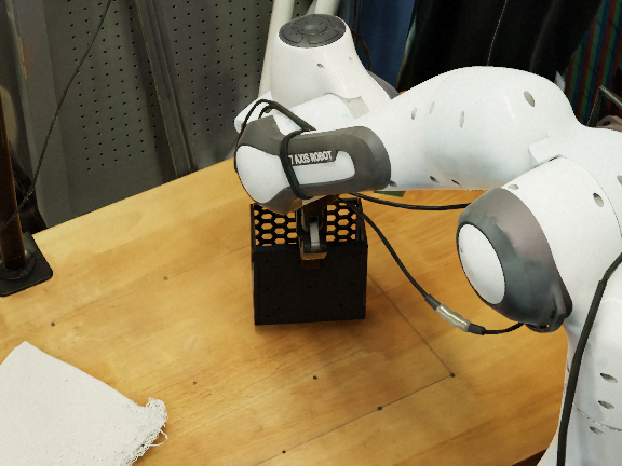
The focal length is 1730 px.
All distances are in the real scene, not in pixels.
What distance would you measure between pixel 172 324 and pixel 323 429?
9.56 inches

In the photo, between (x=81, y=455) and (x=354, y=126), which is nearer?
(x=354, y=126)

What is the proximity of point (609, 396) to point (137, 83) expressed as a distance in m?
1.687

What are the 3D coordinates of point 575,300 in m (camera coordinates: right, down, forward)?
(0.212, 0.054, 1.389)

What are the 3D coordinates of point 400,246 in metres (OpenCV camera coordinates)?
(0.114, 0.017, 2.211)

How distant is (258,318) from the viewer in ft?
6.868

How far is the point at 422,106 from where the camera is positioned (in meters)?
1.526

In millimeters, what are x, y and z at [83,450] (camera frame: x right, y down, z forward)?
(-260, 249, 1976)

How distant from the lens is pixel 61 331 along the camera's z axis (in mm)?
2108

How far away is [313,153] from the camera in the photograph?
162.5 centimetres

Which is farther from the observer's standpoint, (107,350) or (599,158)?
(107,350)

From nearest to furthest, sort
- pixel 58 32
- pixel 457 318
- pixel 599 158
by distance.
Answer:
pixel 599 158 < pixel 457 318 < pixel 58 32

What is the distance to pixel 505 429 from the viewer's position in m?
2.017

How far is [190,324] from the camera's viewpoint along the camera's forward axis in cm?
211.9

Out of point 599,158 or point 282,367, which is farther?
point 282,367

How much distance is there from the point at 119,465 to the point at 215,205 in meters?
0.438

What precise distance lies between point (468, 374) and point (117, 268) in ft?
1.519

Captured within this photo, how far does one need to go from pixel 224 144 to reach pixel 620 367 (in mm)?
1841

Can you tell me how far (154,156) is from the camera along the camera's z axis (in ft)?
10.187

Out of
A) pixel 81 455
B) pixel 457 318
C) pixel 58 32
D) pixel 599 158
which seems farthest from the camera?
pixel 58 32

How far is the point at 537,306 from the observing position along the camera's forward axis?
1.382 m

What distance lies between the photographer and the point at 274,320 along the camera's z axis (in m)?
2.099

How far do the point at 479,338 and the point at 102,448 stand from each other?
0.479 meters
